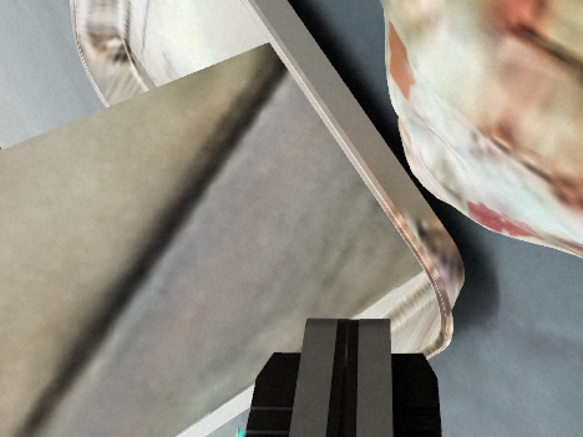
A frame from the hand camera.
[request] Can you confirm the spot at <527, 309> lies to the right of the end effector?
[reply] yes
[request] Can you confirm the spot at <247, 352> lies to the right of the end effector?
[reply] no
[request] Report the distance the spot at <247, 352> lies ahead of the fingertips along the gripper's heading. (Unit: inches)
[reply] 3.3 inches
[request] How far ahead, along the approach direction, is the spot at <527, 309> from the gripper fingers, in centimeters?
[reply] 11.1 centimeters
